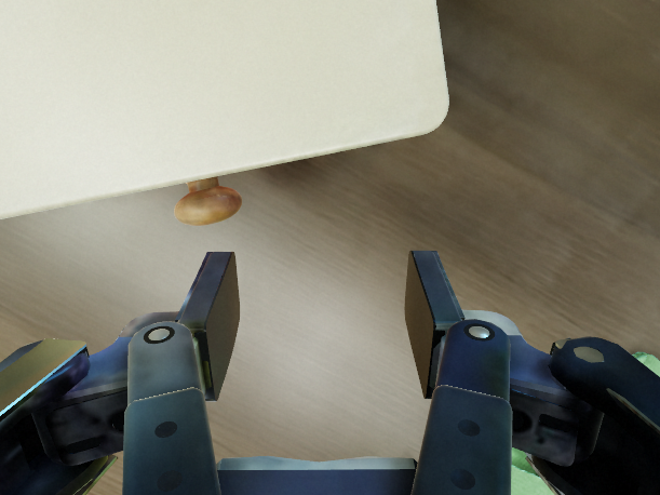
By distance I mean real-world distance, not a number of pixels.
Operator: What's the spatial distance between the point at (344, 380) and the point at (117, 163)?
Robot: 16 cm
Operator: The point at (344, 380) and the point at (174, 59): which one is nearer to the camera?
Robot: the point at (174, 59)
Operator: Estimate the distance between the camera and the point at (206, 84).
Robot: 12 cm
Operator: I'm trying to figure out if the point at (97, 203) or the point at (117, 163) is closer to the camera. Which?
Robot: the point at (117, 163)
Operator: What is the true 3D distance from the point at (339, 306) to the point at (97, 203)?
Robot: 12 cm
